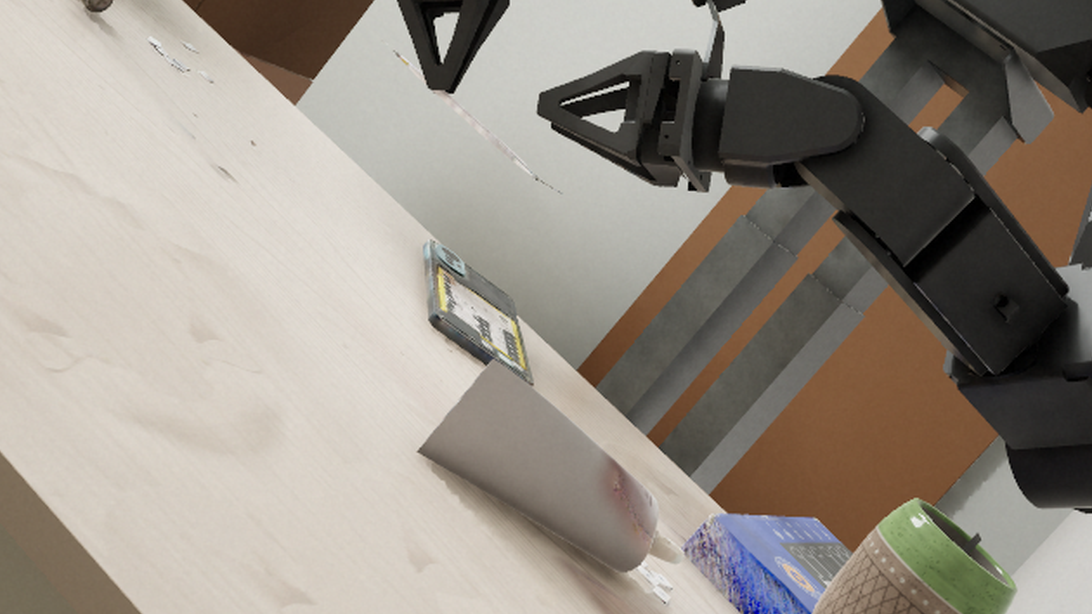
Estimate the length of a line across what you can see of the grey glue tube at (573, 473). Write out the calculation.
Actual span ~ 4.6 cm
Edges: (535, 523), (597, 444)
Span in the image = sqrt((597 - 535)**2 + (523 - 444)**2) = 100 px
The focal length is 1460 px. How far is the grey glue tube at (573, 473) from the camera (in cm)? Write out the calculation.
Distance = focal length * actual span / span in the image = 1460 * 4.6 / 100 = 67.2 cm
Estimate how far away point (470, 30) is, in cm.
93.3
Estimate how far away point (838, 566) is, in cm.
91.1
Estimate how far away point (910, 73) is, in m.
1.398
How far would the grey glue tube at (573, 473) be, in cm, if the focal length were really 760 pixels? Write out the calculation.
Distance = focal length * actual span / span in the image = 760 * 4.6 / 100 = 35.0 cm
